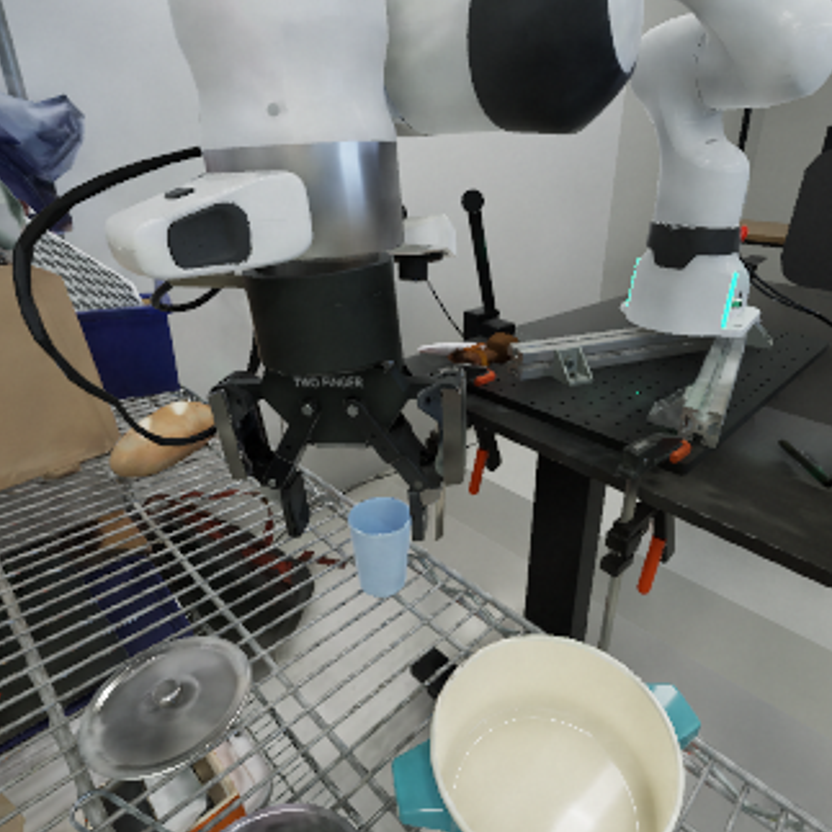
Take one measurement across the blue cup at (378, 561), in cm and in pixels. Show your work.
Physical span ~ 7.8 cm
Opposite edges: (378, 497), (378, 597)
Apparent span = 597 - 497 = 100 px
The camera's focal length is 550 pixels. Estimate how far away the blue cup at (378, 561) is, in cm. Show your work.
Distance from the camera = focal length * physical span / apparent span = 550 * 7.8 / 100 = 42.9 cm
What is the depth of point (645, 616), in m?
1.37
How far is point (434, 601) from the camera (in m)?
1.40
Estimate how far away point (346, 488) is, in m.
1.85
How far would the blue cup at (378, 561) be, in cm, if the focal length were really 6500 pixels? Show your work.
Distance from the camera = focal length * physical span / apparent span = 6500 * 7.8 / 100 = 507.0 cm
